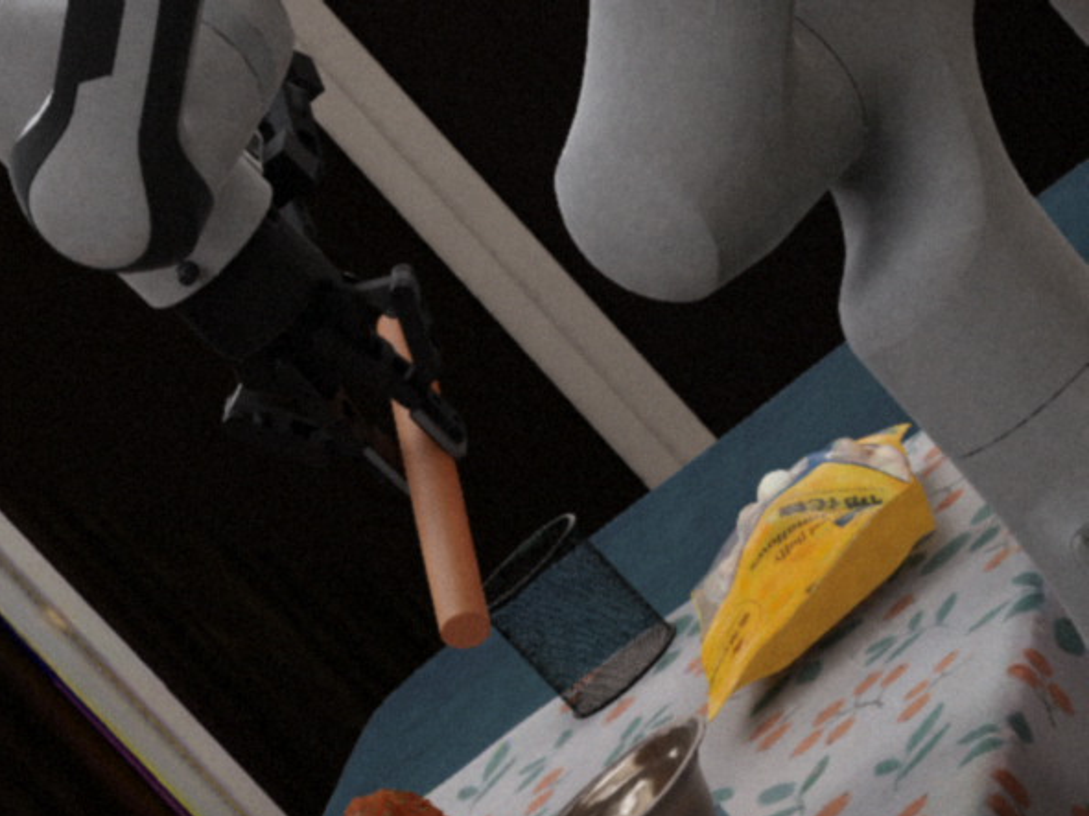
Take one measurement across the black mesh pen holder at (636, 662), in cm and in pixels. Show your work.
Real span ≈ 8.0 cm
Edge pixels: (526, 661), (622, 574)
Span in pixels = √((622 − 526)² + (661 − 574)²) = 130 px
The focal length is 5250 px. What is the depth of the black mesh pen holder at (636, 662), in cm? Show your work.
Depth = focal length × real span / span in pixels = 5250 × 8.0 / 130 = 323.1 cm
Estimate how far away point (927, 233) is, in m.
2.446
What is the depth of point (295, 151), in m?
2.752
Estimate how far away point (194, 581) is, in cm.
377.2
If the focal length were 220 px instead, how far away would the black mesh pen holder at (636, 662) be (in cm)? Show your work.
Depth = focal length × real span / span in pixels = 220 × 8.0 / 130 = 13.5 cm
